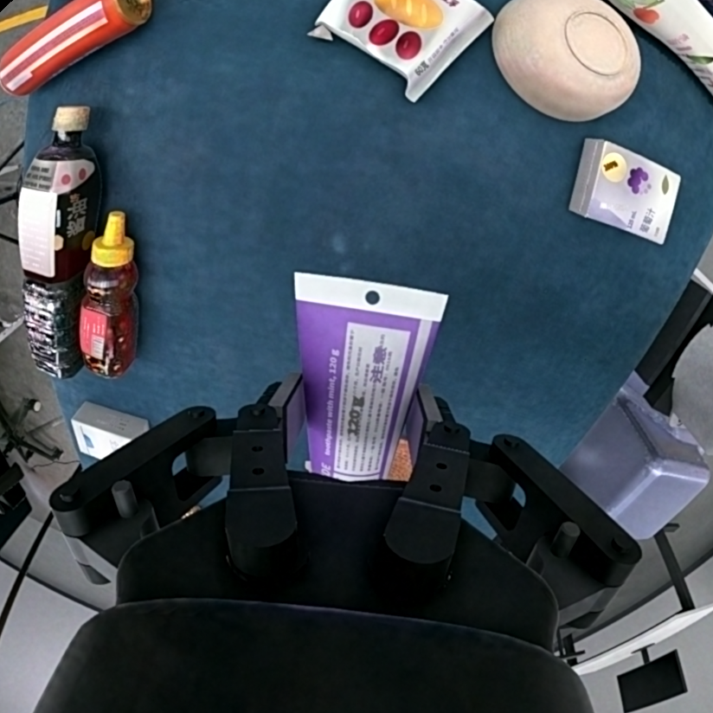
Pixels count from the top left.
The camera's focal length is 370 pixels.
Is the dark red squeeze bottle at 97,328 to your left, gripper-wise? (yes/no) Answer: Yes.
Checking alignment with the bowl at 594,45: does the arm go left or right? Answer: Right.
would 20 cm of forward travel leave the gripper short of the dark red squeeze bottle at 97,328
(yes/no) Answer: No.
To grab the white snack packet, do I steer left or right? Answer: Right.
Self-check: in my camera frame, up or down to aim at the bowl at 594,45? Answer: Up.
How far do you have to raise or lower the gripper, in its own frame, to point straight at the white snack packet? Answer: 23 cm up.
